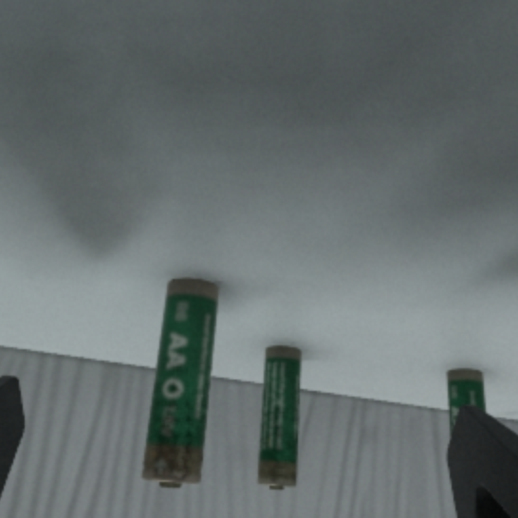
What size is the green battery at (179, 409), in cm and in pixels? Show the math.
Real span: about 4.9 cm
Endpoints: (169, 487), (197, 279)
Span in the image = sqrt((197 - 169)^2 + (487 - 279)^2) = 210 px
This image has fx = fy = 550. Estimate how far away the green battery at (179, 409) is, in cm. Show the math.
Distance from the camera = focal length * real span / span in the image = 550 * 4.9 / 210 = 12.8 cm
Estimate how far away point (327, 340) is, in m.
0.20
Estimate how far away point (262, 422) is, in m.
0.20
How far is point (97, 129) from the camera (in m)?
0.08
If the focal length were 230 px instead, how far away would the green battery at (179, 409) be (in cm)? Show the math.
Distance from the camera = focal length * real span / span in the image = 230 * 4.9 / 210 = 5.4 cm
